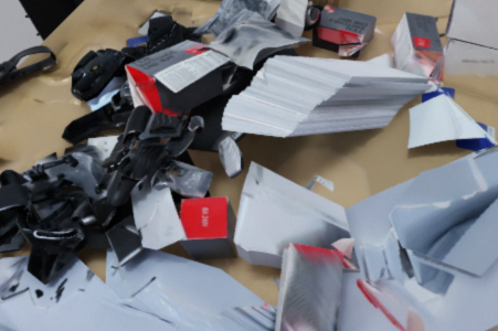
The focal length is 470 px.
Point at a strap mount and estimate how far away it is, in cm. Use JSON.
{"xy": [66, 235], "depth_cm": 55.1}
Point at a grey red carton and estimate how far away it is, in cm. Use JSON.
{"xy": [423, 54], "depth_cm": 68.3}
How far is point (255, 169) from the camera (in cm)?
53.7
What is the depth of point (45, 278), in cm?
54.7
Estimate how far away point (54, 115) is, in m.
0.747
